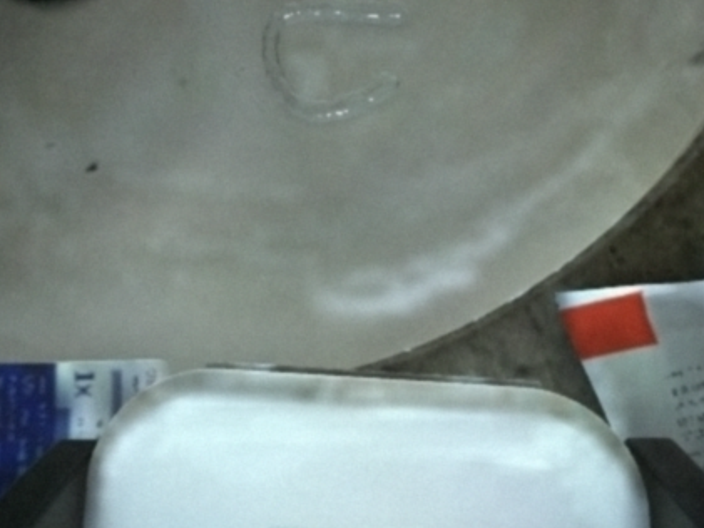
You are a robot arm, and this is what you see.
Q1. whats closer to the camera the point at (300, 174) or the point at (390, 518)
A1. the point at (390, 518)

Q2. Need the closer of the point at (367, 238) and the point at (447, 400) to the camera.
A2. the point at (447, 400)

Q3. Compare the point at (266, 258) with the point at (89, 10): which one is closer to the camera?
A3. the point at (266, 258)

Q4. Give me the range from the camera to the point at (465, 390). Use metres. Roughly is fine.
A4. approximately 0.11 metres

